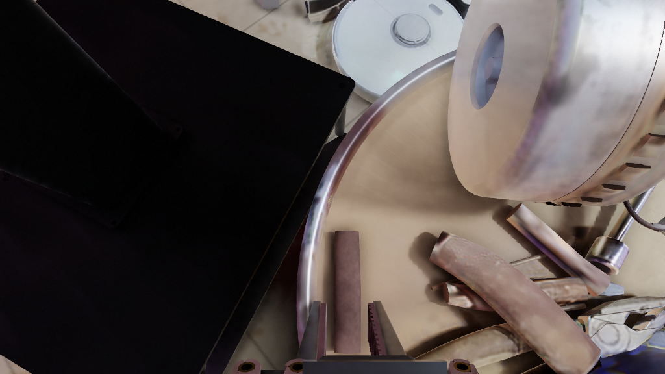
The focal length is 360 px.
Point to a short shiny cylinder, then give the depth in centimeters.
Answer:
(530, 221), 23.7 centimeters

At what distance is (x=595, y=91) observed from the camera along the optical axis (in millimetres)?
135

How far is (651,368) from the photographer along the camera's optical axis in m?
0.189

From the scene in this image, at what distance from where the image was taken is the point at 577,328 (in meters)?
0.202

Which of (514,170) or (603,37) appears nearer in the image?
(603,37)

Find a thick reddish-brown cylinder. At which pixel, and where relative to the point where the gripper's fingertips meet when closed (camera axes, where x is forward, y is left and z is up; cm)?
(502, 296), offset (1.4, -9.0, 0.9)

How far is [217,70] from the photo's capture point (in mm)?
582

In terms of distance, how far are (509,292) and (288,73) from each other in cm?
48.1

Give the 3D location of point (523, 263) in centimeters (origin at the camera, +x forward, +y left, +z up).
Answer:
(23.8, -12.7, -5.1)

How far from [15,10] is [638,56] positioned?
0.405m

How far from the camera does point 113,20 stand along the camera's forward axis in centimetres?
61.0

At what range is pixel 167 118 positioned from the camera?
1.824 feet

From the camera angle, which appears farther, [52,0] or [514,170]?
[52,0]

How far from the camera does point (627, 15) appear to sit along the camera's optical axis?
128 millimetres

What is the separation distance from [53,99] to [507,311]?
16.74 inches

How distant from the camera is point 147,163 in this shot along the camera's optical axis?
521 mm

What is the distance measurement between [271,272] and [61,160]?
0.372m

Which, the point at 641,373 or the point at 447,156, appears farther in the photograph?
the point at 447,156

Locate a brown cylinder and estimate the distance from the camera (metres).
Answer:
[350, 325], 0.218 metres

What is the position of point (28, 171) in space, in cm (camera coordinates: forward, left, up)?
(35.7, 30.3, 1.5)
